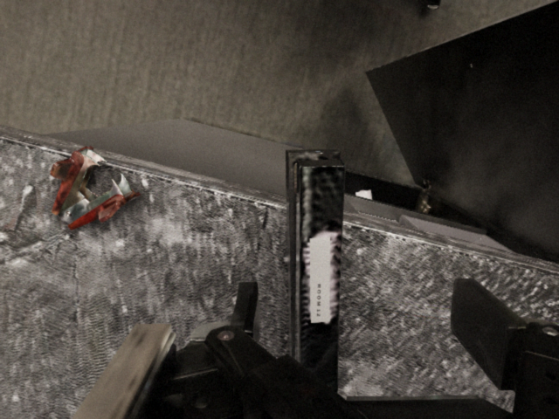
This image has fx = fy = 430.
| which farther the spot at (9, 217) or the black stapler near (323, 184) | the spot at (9, 217) |
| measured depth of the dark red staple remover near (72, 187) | 27.5 cm |
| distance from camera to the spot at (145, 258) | 30.7 cm |
